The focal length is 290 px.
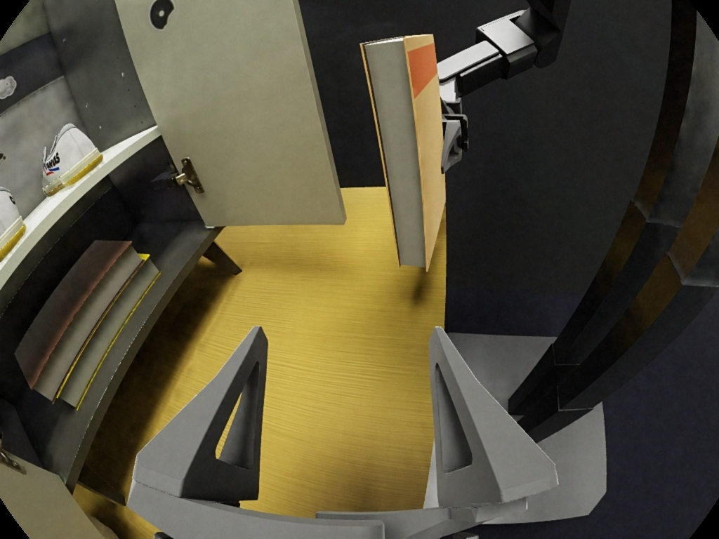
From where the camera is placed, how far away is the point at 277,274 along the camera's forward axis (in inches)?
21.08

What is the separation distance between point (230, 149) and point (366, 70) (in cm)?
21.7

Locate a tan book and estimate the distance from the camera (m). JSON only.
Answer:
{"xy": [418, 176], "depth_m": 0.268}

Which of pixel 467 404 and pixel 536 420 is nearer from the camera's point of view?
pixel 467 404

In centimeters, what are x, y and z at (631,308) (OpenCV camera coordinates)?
(32.6, 4.7, 24.2)

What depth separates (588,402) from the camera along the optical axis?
362 mm

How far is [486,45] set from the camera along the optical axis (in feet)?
1.306

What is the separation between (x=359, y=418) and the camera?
331 mm

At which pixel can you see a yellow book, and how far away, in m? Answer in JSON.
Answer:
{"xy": [76, 391], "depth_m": 0.238}

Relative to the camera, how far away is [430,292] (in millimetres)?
450

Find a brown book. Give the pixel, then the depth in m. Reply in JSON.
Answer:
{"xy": [79, 312], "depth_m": 0.257}

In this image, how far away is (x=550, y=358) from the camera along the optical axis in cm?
48.4

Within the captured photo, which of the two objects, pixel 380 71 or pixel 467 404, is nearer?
pixel 467 404

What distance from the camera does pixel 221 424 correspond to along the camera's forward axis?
0.255 ft

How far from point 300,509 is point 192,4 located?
0.587 m

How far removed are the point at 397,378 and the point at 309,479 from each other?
17.1cm

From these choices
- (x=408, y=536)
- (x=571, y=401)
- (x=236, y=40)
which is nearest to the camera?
(x=408, y=536)

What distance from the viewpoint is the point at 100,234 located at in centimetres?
45.4

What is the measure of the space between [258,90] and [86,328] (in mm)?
376

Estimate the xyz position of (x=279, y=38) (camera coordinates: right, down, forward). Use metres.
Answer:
(-0.080, -0.231, 0.223)

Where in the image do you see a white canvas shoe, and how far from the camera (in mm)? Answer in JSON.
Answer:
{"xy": [80, 161], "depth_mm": 230}
